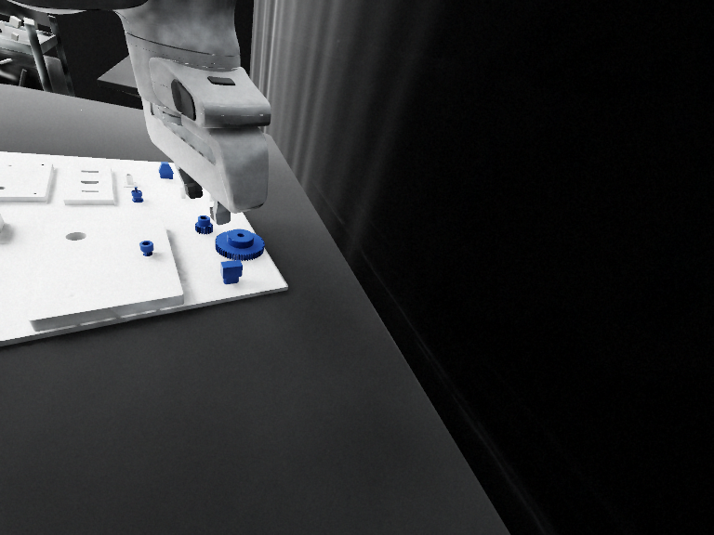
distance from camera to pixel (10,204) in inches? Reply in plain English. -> The camera sees pixel (10,204) at a depth of 13.2 inches.
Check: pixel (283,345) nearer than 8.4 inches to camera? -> nope
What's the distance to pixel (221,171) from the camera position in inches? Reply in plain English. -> The range from the camera to pixel (221,171) is 9.7 inches.
